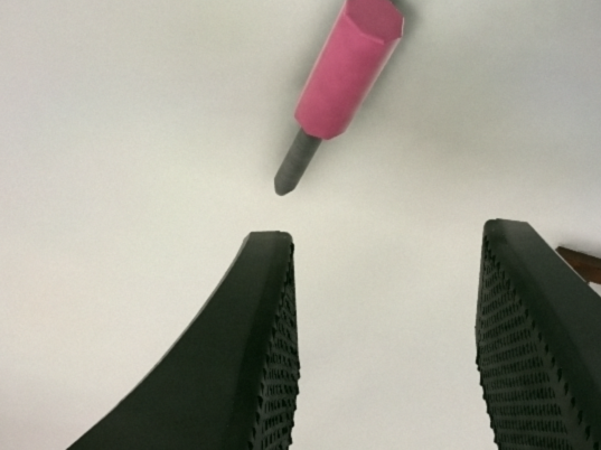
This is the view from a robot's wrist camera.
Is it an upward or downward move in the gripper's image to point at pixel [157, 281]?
Down

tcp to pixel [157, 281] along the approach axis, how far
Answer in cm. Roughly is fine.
Roughly 11 cm

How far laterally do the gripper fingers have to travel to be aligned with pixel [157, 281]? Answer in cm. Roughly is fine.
Left: 7 cm

